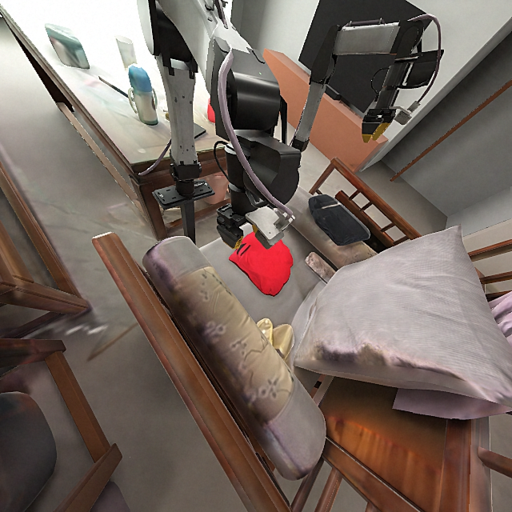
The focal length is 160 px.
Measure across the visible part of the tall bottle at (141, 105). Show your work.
Actual span: about 10.9 cm
Endpoints: (131, 106), (157, 105)
Span in pixels = sqrt((157 - 131)^2 + (106 - 105)^2) = 26 px
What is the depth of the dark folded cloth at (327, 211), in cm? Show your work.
Actual span: about 24.6 cm
Endpoints: (312, 196), (357, 241)
Span in pixels = sqrt((357 - 312)^2 + (241 - 196)^2) = 64 px
Depth = focal length * actual span / span in pixels = 160 * 24.6 / 64 = 61.5 cm
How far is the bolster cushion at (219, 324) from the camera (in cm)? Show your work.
Actual span: about 57.3 cm
Endpoints: (161, 240), (315, 464)
Span in pixels = sqrt((315 - 161)^2 + (464 - 240)^2) = 272 px
Depth = focal length * actual span / span in pixels = 160 * 57.3 / 272 = 33.7 cm
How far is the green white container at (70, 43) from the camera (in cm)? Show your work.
Actual span: about 11.1 cm
Endpoints: (55, 51), (79, 39)
Span in pixels = sqrt((79 - 55)^2 + (51 - 39)^2) = 27 px
Depth = focal length * actual span / span in pixels = 160 * 11.1 / 27 = 65.8 cm
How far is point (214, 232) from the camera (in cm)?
113.3
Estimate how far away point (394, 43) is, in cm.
47.2
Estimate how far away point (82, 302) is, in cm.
70.9
